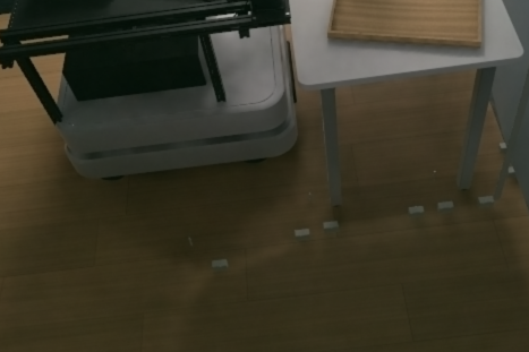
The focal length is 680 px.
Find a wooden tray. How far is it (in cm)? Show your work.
Pixel: (459, 43)
Edges: (329, 33), (477, 42)
Size in the image = √((477 - 329)² + (42 - 33)²) = 148 px
True size ≈ 39.4 cm
Depth = focal length × true size / size in the image = 680 × 39.4 / 148 = 181.0 cm
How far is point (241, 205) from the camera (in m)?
2.436
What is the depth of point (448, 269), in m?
2.201
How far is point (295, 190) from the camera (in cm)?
245.1
